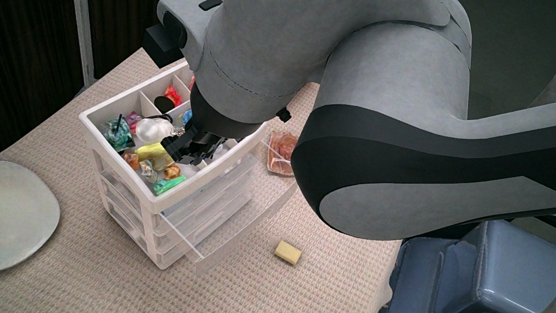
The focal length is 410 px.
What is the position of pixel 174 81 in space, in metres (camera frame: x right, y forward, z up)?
(-0.154, 0.610, 0.112)

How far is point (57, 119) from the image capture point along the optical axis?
0.806 metres

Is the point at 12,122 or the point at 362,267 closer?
the point at 362,267

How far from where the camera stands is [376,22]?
25.1 centimetres

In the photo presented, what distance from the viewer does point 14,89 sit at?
1258 millimetres

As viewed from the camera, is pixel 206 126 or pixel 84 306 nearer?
pixel 206 126

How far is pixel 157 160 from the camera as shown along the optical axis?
550mm

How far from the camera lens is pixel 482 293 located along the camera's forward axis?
2.385ft

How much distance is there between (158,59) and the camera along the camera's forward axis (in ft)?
1.146

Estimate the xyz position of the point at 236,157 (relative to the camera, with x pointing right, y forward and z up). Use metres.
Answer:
(-0.059, 0.586, -0.001)

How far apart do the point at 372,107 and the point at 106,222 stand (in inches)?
23.90

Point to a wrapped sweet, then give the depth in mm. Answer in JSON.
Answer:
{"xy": [145, 167], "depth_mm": 515}

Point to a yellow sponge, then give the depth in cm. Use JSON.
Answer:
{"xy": [283, 250], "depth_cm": 70.8}

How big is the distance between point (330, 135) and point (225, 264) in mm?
530

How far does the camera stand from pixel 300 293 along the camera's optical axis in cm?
68.6

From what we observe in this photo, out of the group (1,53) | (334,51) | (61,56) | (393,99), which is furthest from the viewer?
(61,56)

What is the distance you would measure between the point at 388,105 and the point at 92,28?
61.00 inches

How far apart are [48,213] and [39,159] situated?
4.87 inches

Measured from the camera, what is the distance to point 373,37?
0.808 feet
